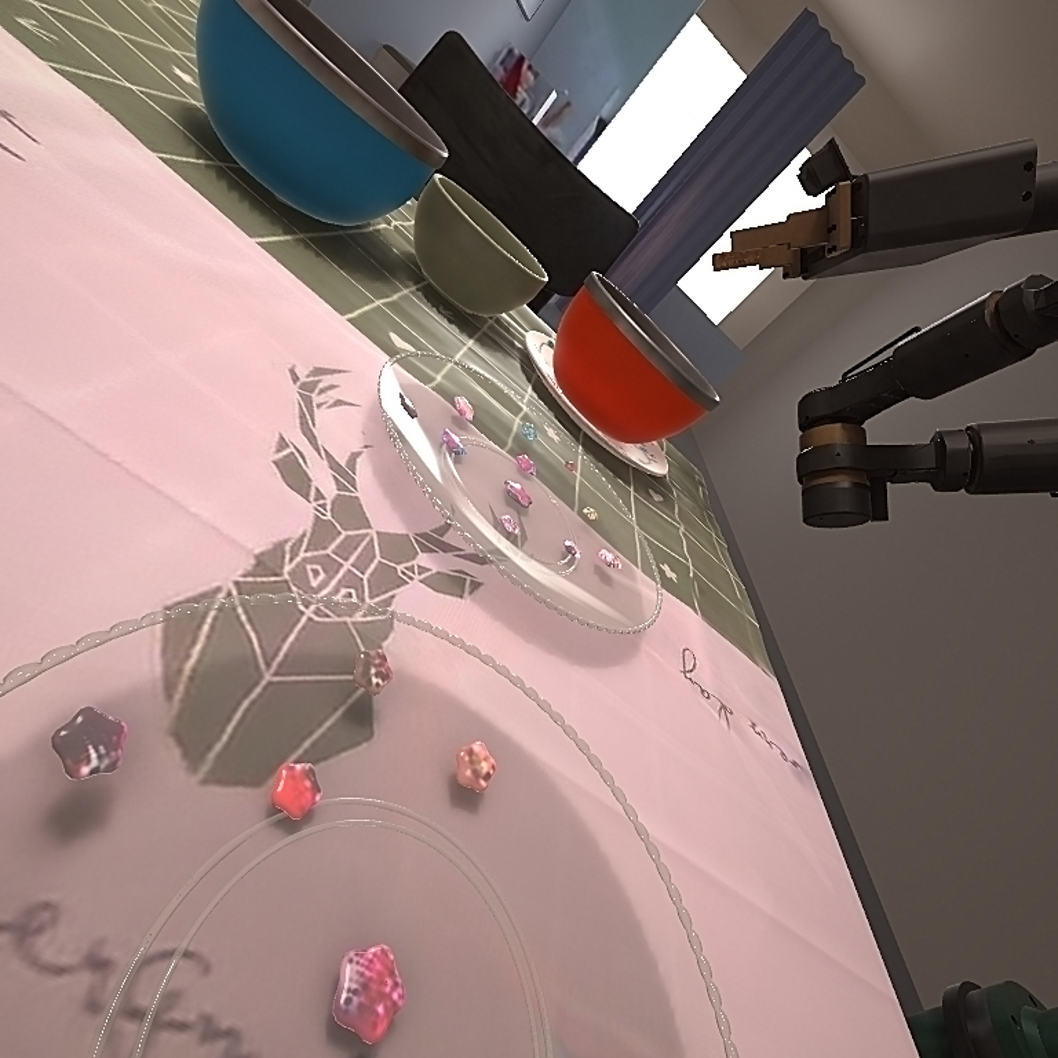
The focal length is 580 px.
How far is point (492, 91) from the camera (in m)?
0.88
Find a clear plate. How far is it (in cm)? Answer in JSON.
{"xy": [433, 418], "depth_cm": 23.1}
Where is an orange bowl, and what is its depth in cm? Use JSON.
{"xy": [626, 386], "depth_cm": 35.6}
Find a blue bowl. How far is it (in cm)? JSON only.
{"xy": [356, 149], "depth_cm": 26.8}
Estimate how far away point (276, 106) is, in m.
0.25
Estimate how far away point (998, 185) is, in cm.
33.4
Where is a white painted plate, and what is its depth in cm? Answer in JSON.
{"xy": [628, 452], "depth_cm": 41.3}
